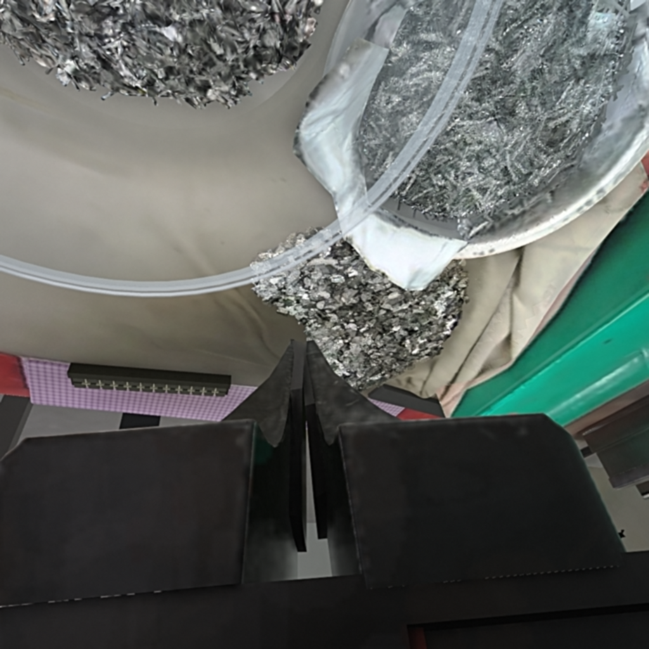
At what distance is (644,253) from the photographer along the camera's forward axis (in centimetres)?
18.5

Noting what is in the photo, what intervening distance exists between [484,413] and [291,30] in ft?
0.76

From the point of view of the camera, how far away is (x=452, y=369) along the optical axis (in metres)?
0.27

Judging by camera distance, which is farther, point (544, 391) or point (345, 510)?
point (544, 391)

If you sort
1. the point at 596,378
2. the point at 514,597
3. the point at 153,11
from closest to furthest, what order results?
the point at 514,597 < the point at 153,11 < the point at 596,378

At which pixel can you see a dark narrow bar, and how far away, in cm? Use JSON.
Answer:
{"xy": [192, 383], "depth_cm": 25.2}

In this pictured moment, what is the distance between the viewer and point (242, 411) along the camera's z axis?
0.09 meters

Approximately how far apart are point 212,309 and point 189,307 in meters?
0.01

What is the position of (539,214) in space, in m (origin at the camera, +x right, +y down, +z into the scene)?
(0.095, -0.048, 0.173)

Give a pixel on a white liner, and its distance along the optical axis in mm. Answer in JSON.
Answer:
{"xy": [424, 246], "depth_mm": 172}

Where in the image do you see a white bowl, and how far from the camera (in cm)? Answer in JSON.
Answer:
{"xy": [501, 229], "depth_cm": 18.0}

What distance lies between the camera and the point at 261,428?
7.4 cm

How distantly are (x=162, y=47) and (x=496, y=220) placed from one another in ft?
0.48

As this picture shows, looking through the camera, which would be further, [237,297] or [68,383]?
[68,383]

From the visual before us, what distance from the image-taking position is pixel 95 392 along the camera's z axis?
10.21 inches

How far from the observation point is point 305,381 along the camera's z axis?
0.10m

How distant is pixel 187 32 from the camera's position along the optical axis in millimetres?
107

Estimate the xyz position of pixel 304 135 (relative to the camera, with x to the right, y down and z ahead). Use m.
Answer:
(-0.006, -0.059, 0.123)

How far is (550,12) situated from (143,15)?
0.12 meters

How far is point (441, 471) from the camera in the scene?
31 millimetres
